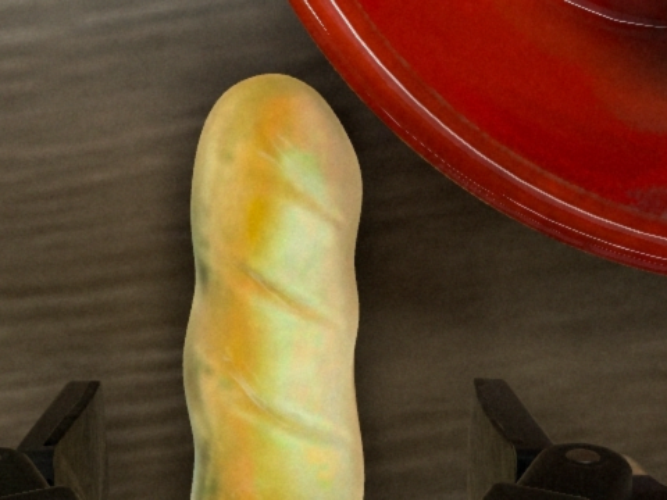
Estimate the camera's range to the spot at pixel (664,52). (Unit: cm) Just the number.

17.6

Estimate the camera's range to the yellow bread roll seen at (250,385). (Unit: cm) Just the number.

16.4

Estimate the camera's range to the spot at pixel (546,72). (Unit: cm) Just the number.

16.6

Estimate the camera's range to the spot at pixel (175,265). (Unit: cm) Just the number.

18.6

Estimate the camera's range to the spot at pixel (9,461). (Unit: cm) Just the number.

12.6

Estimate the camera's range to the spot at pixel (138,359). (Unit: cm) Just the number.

18.9

